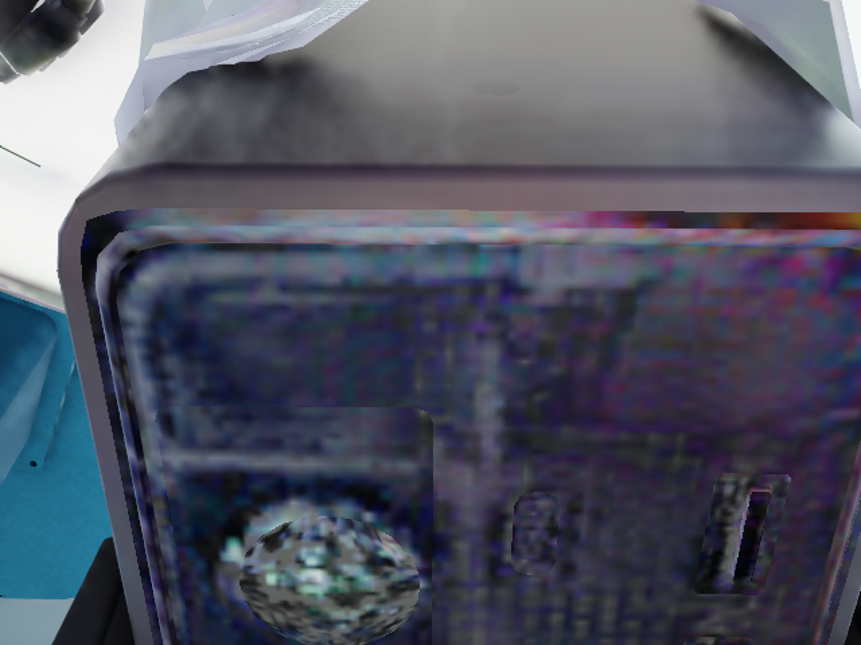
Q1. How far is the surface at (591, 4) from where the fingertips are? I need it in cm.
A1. 7.5 centimetres

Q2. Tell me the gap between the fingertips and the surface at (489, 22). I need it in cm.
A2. 6.9 centimetres

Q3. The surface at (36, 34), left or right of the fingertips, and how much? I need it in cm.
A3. 8.5 centimetres left

